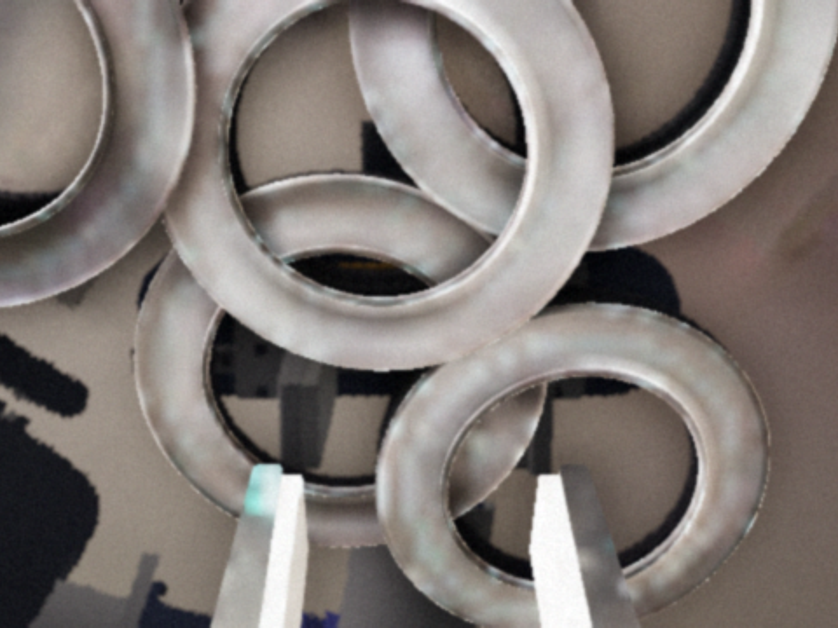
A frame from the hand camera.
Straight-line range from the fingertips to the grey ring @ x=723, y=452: 52mm.
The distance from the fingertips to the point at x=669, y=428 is 45mm.
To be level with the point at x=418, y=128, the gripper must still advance 22mm.
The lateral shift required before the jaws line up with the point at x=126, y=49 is 39mm to the left.
